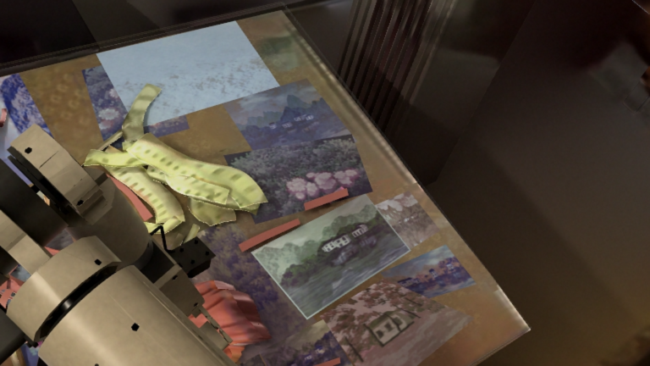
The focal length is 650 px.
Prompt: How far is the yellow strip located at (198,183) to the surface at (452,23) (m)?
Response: 0.718 meters

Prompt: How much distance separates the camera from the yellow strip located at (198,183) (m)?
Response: 0.772 meters

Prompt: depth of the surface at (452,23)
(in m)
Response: 1.277 meters

